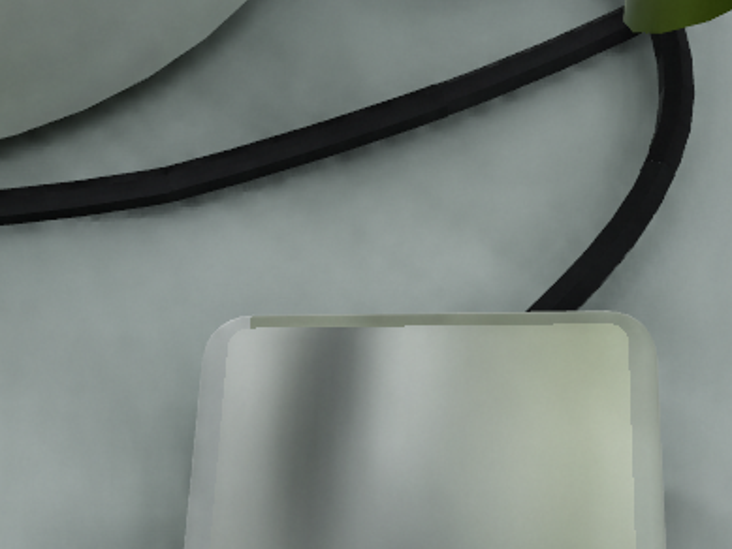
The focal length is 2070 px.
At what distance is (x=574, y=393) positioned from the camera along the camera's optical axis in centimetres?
20.1

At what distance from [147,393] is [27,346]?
0.02 metres

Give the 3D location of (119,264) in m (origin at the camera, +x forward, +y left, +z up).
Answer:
(0.254, 0.030, 0.001)

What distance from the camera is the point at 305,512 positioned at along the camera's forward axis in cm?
19.6

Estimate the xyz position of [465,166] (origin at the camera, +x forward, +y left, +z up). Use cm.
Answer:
(25.9, -1.2, 1.3)

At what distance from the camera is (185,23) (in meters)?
0.26

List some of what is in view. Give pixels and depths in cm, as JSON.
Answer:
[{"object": "small white charger", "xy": [347, 544], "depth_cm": 19.3}]

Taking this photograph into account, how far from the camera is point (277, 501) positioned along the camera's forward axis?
19.7cm

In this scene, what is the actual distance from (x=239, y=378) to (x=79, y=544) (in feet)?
0.13

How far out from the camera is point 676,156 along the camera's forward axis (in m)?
0.24

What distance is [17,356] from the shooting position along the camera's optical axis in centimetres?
24.7

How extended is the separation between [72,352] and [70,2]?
4.1 centimetres

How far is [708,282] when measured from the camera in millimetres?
246

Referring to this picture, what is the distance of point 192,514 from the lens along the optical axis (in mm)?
198

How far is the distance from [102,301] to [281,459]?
0.192 feet
